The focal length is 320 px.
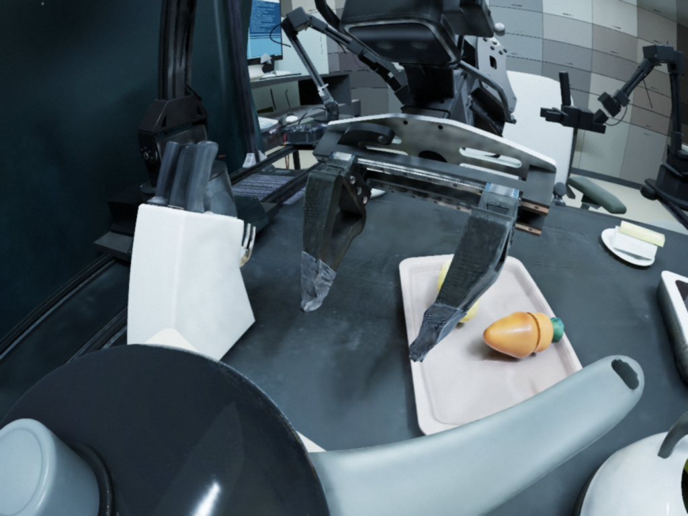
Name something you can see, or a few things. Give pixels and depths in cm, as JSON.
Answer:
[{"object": "toy carrot", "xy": [545, 330], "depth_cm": 21.7}, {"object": "knife block", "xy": [205, 156], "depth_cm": 20.5}]

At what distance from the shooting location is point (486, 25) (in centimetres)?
9.7

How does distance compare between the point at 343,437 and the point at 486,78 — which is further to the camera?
the point at 343,437

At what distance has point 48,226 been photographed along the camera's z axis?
329mm

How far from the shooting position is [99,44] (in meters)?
0.352

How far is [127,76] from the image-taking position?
16.04 inches

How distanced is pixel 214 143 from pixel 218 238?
0.237 ft

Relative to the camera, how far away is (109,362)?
7.3 centimetres

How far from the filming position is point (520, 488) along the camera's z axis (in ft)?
0.157

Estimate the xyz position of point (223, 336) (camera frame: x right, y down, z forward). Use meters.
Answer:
(-0.103, 0.067, 0.252)

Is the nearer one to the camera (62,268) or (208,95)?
(62,268)

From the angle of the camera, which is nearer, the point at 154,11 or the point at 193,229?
the point at 193,229

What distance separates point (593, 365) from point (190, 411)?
0.103 m

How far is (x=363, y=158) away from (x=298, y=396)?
0.585ft

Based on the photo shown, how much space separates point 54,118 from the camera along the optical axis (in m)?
0.306

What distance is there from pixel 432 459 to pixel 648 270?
0.489 metres

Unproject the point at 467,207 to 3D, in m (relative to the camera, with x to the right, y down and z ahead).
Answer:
(0.072, -0.029, 0.176)

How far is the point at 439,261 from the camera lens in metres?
0.345
